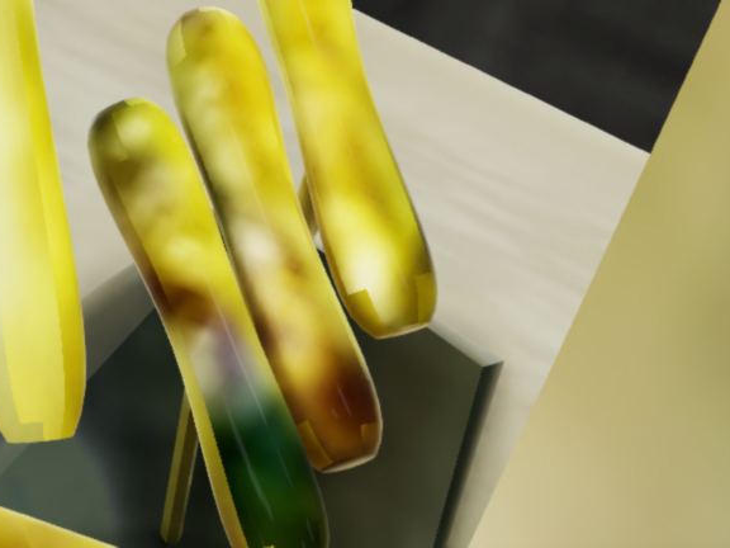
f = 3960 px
> depth of the yellow rod at pixel [243, 449]
Use centimeters. Use a full sentence.
The yellow rod at pixel [243, 449] sits 53.5 cm from the camera.
> In three-dimensional space, how far apart are the yellow rod at pixel [243, 449] and the surface at [402, 326] (centimeters)? Use a full sentence.
As the crow flies, the yellow rod at pixel [243, 449] to the surface at [402, 326] is 4.0 cm.
> What's the camera's distance to the surface at [616, 189] (centimeters)? Use a full sentence.
The distance from the camera to the surface at [616, 189] comes out to 69.8 cm.
> Taking the surface at [223, 303] as the reference, how far behind it is the surface at [416, 174] in depth (centimeters)? Use a full sentence.
Along the viewing axis, the surface at [416, 174] lies beyond the surface at [223, 303] by 15.0 cm.
> Camera-wise, the surface at [714, 267] or the surface at [228, 448], which is closer? Use a full sentence.
Of the surface at [714, 267] and the surface at [228, 448], the shallower in depth is the surface at [714, 267].
> Camera distance of the surface at [402, 326] (centimeters)? Use a full sentence.
The scene depth at the surface at [402, 326] is 56.4 cm.
